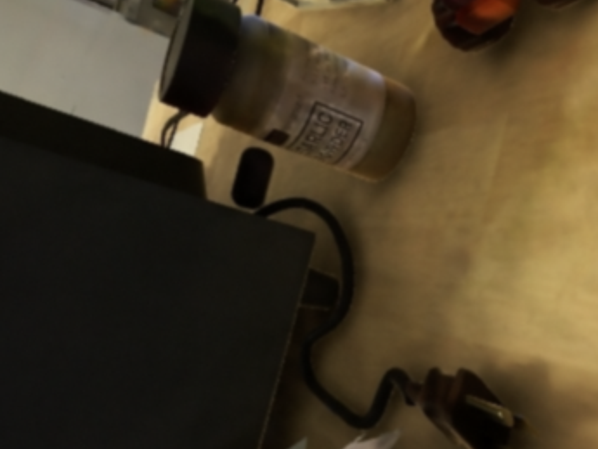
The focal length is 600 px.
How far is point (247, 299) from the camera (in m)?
0.259
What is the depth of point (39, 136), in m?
0.283
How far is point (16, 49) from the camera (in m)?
1.562
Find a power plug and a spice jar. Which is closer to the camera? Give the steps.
Power plug: at (449, 396), depth ≈ 16.8 cm
Spice jar: at (278, 108), depth ≈ 23.5 cm
Depths: 16.8 < 23.5
Closer to the camera: power plug
